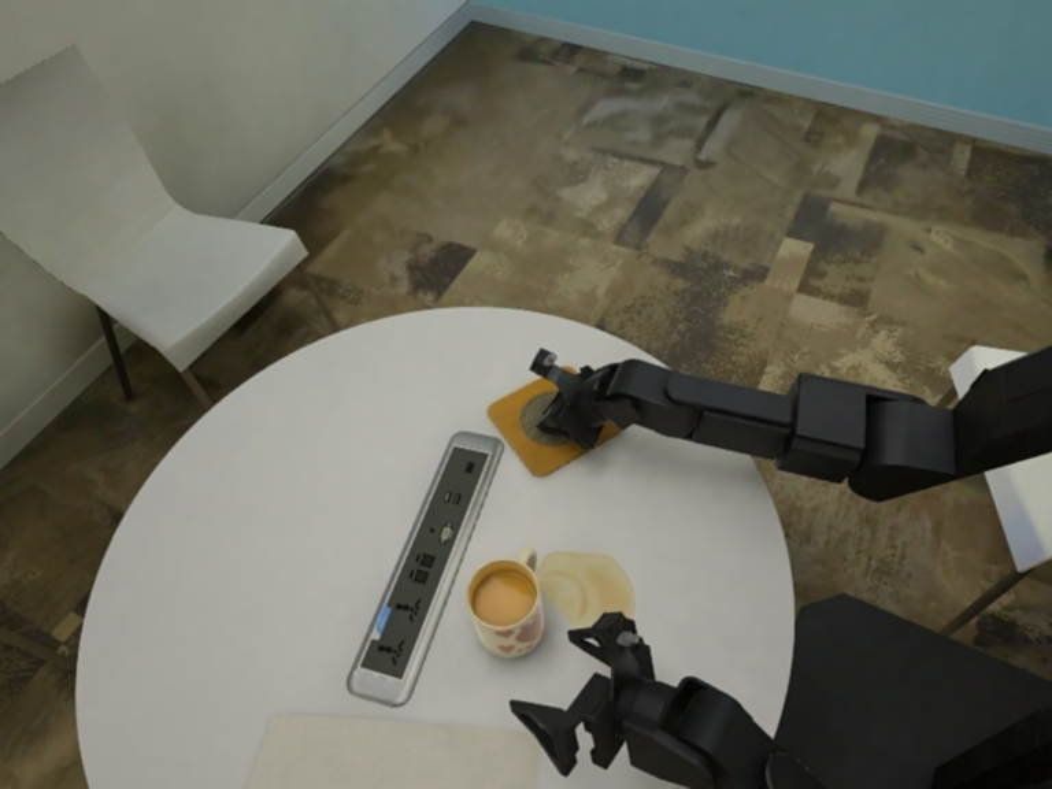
the table power strip long side (cm):
37.7
camera depth of the table power strip (cm):
99.5
closer to viewer the cream rectangular sheet seen at (289, 729) vs the white chair seen at (184, 280):
cream rectangular sheet
distance the cream rectangular sheet seen at (289, 729) to the white chair seen at (184, 280) (cm):
129.1
